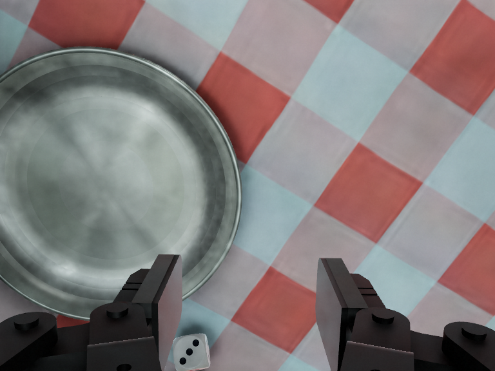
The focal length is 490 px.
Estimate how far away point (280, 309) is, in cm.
26.9
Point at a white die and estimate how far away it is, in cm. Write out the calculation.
Pixel: (189, 352)
Edges: (173, 355), (208, 350)
Size in the image = sqrt((208 - 173)**2 + (355 - 350)**2) = 35 px
Actual size ~ 1.9 cm
Distance = focal length * actual size / size in the image = 490 * 1.9 / 35 = 26.6 cm
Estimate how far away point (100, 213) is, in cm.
25.1
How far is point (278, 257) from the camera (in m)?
0.260
